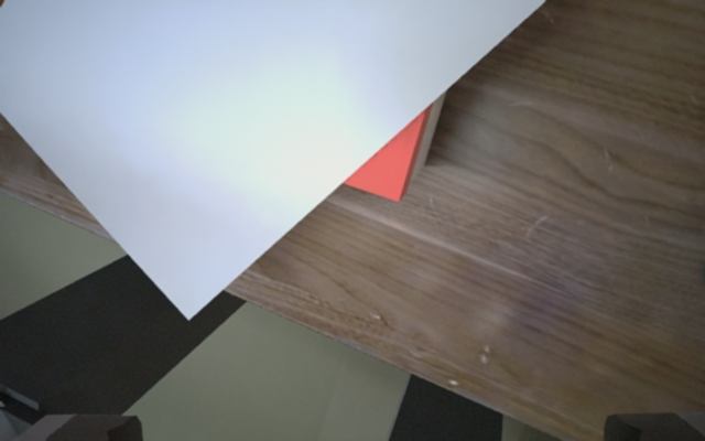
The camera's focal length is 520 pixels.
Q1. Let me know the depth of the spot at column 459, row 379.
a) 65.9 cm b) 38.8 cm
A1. b

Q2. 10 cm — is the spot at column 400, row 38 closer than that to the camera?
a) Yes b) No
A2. b

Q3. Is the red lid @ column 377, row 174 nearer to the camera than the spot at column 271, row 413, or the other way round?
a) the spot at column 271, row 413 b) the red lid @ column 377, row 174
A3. b

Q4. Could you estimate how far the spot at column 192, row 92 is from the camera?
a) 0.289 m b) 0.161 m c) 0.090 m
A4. a

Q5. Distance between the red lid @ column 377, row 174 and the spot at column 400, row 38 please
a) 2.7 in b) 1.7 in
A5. a

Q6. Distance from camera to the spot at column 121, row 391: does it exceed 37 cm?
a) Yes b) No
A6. a

